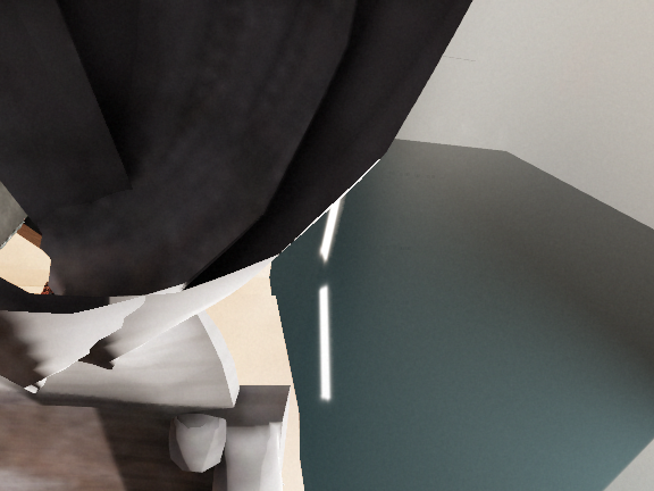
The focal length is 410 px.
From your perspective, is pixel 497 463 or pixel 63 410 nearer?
pixel 63 410

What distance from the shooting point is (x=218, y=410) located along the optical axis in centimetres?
6.8

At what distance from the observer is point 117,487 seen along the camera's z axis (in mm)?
81

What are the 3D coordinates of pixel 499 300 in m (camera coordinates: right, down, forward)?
(0.522, 0.169, 1.307)

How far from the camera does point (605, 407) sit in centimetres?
99.5

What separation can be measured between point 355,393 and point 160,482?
2.728 ft

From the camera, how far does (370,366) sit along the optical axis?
0.94 metres

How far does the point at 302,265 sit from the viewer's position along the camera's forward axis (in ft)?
4.12

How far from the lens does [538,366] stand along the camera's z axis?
1.07 m

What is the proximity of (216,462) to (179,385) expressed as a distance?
17 millimetres

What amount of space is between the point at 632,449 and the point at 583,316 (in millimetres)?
492

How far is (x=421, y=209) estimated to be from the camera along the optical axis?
6.060 feet

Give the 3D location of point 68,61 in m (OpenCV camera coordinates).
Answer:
(-0.012, -0.008, 0.017)

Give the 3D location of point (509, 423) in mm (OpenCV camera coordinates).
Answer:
(375, 370, 889)

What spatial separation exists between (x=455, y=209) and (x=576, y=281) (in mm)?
572

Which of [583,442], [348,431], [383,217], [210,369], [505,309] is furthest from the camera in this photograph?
[383,217]

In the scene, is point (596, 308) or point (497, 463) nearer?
point (497, 463)

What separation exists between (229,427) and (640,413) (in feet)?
4.05

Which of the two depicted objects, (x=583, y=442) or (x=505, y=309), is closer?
(x=583, y=442)

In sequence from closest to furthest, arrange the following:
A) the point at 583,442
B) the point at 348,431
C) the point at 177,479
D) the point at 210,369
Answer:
the point at 210,369 < the point at 177,479 < the point at 348,431 < the point at 583,442

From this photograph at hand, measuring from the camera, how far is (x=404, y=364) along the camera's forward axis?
0.97 metres

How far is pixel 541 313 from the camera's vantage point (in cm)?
129.3

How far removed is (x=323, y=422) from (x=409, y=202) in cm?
128.5
